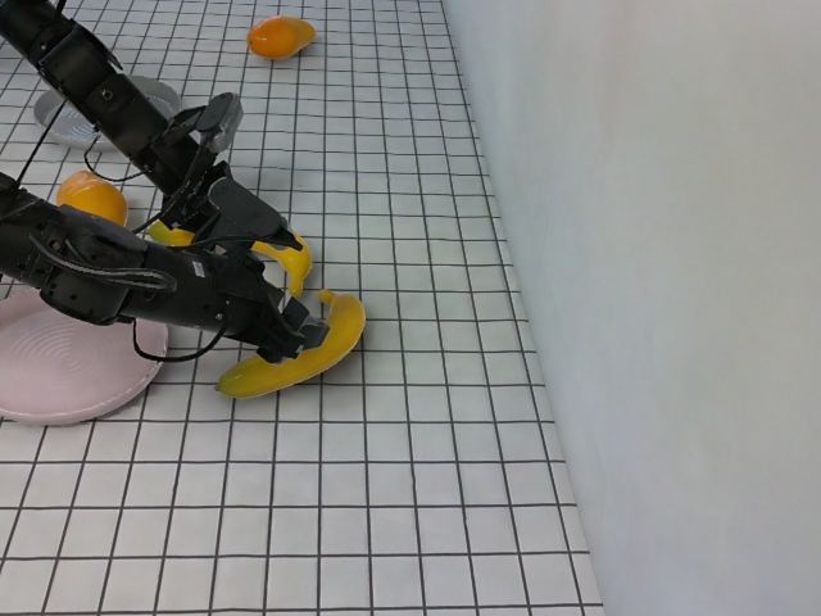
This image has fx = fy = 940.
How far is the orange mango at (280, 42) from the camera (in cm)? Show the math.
Real size ≈ 6.4 cm
Opposite edges: (280, 15), (280, 58)
Size in pixels = 58 - 15 = 43 px
Distance = focal length * real size / size in pixels = 940 * 6.4 / 43 = 139.9 cm
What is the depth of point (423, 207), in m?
1.121
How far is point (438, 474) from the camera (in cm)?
80.1
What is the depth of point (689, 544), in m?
0.551
